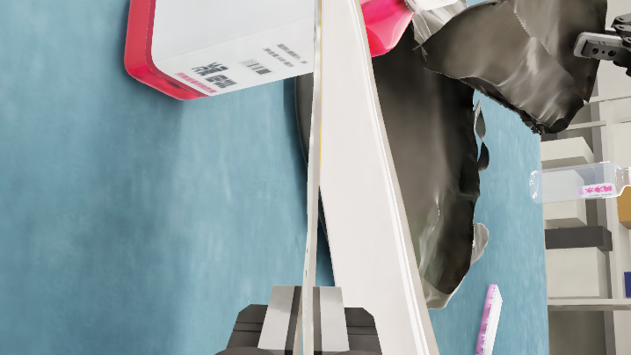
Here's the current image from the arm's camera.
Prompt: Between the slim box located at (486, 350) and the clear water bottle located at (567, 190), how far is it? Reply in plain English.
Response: It comes to 39.5 cm.

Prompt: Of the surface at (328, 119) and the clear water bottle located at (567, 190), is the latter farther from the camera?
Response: Yep.

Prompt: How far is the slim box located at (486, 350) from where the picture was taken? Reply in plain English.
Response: About 83.7 cm.

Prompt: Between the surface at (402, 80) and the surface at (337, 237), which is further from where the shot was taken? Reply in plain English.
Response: The more distant is the surface at (402, 80).

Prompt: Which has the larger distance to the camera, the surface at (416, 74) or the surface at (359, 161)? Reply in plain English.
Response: My answer is the surface at (416, 74).

